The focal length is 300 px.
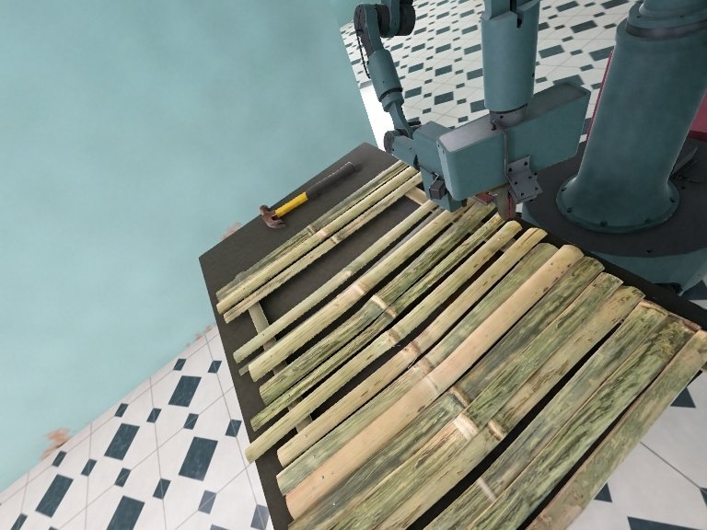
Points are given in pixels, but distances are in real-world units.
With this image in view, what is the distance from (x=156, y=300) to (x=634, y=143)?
1.552m

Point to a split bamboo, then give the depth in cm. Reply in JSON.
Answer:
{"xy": [621, 375], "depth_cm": 36.3}

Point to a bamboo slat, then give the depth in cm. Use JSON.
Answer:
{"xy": [476, 260], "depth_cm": 53.1}

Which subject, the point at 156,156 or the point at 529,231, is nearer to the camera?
the point at 529,231

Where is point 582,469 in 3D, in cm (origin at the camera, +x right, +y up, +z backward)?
(25.0, -22.4, -32.9)

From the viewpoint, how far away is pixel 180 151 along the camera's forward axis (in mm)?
1004

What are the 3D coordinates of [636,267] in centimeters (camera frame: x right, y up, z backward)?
(67.3, -0.5, -71.6)

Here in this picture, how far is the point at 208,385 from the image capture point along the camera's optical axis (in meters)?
1.243

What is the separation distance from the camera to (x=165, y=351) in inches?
53.63

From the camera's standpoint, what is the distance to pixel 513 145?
0.338m

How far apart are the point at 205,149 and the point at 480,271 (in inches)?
38.63

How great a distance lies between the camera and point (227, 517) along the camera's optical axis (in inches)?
36.15

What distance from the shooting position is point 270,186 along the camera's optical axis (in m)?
1.232

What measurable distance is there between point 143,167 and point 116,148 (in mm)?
80

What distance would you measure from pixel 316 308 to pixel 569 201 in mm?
744

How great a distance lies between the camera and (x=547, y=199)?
883 millimetres

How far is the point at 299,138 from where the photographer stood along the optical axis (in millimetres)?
1196

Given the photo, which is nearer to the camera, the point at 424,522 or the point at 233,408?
the point at 424,522

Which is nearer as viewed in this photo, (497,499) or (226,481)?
(497,499)
